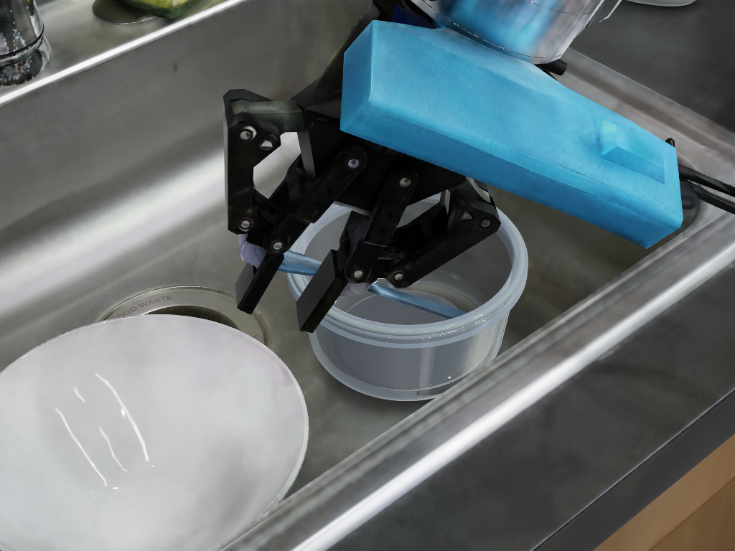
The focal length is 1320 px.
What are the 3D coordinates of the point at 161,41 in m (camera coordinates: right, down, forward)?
(-0.137, -0.155, 0.878)

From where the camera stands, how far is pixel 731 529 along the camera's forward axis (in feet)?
2.697

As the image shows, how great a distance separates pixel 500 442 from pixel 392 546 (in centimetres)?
7.6

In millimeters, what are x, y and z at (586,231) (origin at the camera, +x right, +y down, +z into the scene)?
(141, -28, 850)

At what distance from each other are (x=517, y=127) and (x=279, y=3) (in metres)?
0.499

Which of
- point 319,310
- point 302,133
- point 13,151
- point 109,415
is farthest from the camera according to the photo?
point 13,151

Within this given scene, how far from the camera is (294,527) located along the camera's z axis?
21.98 inches

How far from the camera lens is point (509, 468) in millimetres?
589

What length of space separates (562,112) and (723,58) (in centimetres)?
39.9

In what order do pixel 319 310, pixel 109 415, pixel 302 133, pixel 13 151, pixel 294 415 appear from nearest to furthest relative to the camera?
1. pixel 302 133
2. pixel 319 310
3. pixel 294 415
4. pixel 109 415
5. pixel 13 151

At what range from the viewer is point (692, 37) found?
0.862m

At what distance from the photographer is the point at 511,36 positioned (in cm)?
49.8

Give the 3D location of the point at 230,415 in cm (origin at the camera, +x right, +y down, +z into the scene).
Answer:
(-7.6, 7.7, 73.3)

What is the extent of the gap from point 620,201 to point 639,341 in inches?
7.17

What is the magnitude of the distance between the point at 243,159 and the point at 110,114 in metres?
0.350

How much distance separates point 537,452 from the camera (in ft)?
1.954

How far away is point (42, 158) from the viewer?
33.78 inches

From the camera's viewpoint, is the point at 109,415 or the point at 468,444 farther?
the point at 109,415

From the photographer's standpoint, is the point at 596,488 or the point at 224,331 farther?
the point at 224,331

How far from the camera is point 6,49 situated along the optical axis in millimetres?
813

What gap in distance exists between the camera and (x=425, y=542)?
0.559 m

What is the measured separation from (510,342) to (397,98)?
412 millimetres

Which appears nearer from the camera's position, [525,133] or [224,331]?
[525,133]
